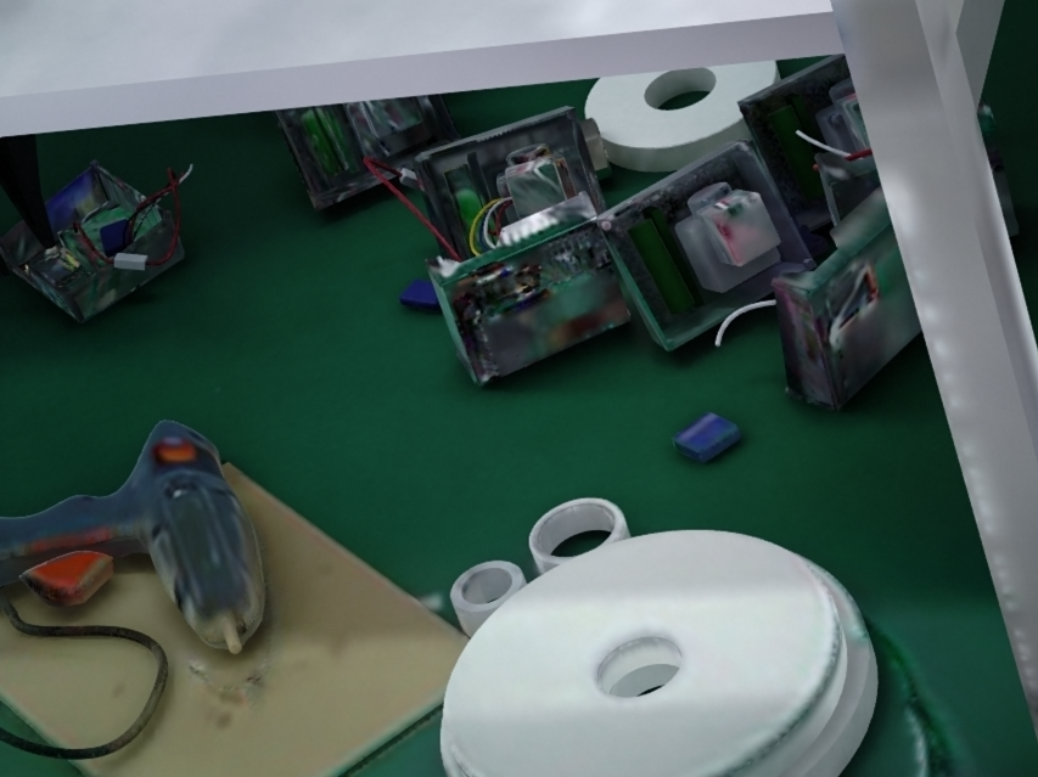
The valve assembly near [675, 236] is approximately 0.10 m in width.
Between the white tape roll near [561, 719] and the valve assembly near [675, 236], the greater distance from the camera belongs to the valve assembly.
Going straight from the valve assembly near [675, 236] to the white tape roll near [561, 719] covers 0.35 m.
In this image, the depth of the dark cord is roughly 1.82 m.
